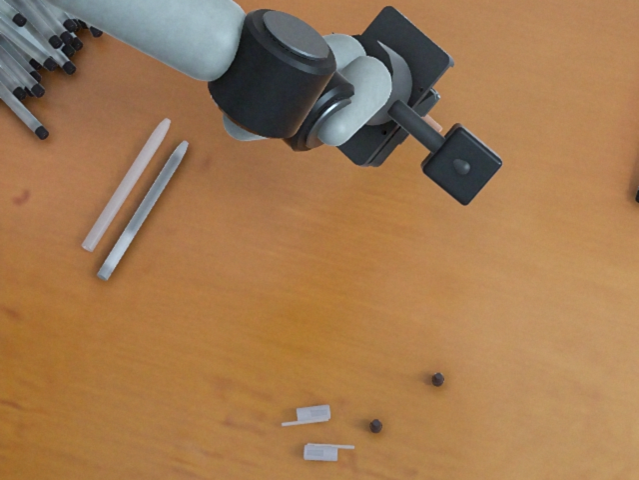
<question>What's the distance from my viewpoint to the spot at (213, 219), in cm? Tell me briefly.</question>
<answer>Approximately 114.3 cm.</answer>
<question>Measure how far the spot at (469, 225) and the pale pen barrel at (93, 240) are from each other. In cm, please. Tell me briefly.</question>
<answer>Looks like 29.1 cm.</answer>
<question>Is the separation between the pale pen barrel at (93, 240) and the camera under 60 cm? Write 1 for yes and 0 for no.</question>
<answer>0</answer>
<question>Find the depth of the spot at (277, 216). In cm, please. Answer in a sentence.</question>
<answer>That's 114.4 cm.</answer>
